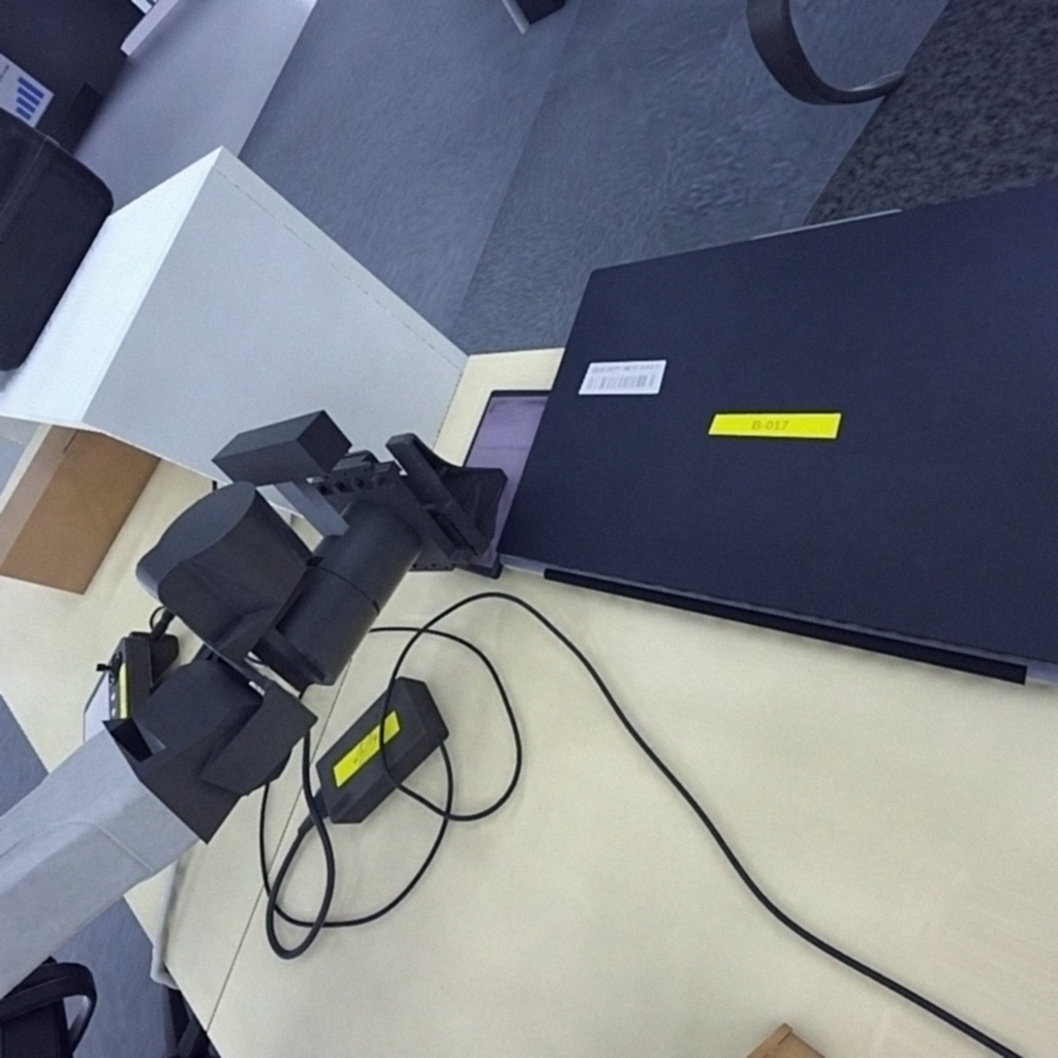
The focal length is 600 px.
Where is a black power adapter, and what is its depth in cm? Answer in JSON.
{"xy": [348, 774], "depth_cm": 44.1}
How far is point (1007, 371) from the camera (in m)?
0.288
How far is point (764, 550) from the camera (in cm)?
32.6
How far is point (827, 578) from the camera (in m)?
0.303
